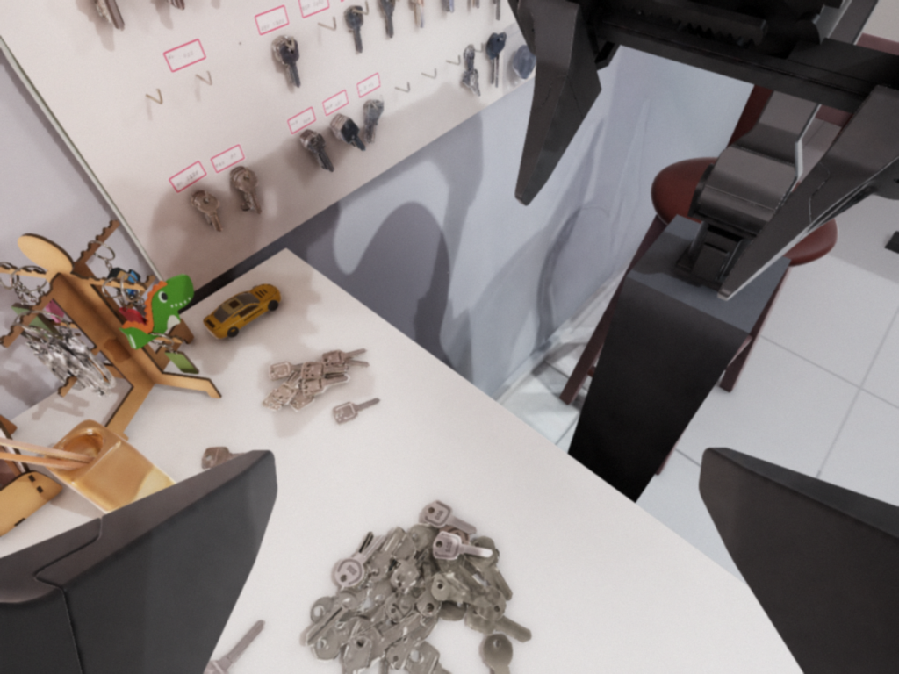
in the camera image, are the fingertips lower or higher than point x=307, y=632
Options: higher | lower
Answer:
higher
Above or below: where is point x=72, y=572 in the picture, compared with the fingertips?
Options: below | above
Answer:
below
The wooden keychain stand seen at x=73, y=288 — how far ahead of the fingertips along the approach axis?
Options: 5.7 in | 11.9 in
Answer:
11.9 in
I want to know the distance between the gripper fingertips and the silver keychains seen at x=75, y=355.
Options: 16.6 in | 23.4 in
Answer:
16.6 in
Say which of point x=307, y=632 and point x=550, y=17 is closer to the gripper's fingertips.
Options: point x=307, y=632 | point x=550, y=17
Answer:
point x=550, y=17
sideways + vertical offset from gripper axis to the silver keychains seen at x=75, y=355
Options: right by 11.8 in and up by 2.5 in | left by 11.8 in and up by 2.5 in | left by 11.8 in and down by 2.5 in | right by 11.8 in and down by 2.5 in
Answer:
left by 11.8 in and down by 2.5 in
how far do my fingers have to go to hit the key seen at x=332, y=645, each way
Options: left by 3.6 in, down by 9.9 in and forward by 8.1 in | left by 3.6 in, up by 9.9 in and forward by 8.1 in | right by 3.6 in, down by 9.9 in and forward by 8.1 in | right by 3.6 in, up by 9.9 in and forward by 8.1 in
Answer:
left by 3.6 in, down by 9.9 in and forward by 8.1 in
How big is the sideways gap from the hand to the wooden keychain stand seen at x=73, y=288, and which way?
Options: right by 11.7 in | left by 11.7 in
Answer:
left by 11.7 in
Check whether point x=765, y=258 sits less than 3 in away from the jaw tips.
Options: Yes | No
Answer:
No
